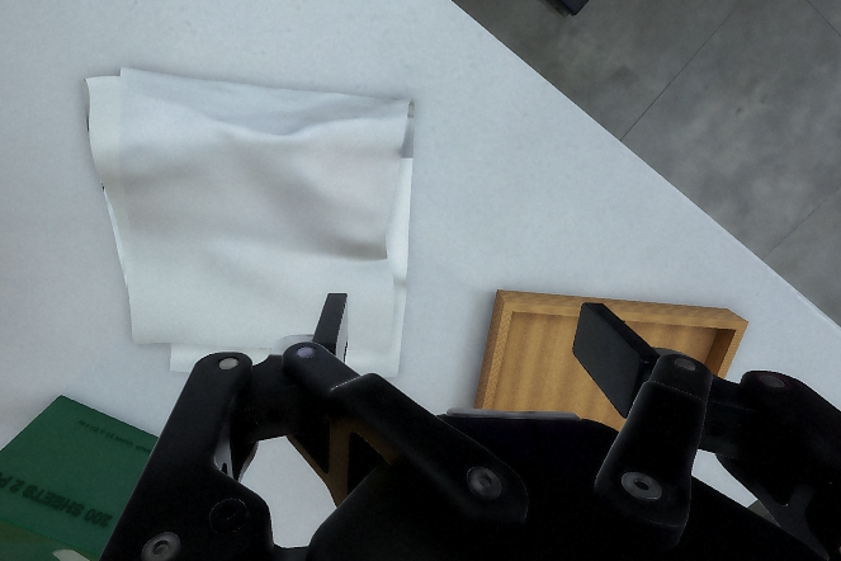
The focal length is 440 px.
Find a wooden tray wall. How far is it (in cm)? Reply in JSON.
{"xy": [568, 302], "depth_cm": 37.3}
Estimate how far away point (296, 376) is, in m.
0.106
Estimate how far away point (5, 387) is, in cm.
41.9
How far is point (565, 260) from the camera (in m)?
0.377
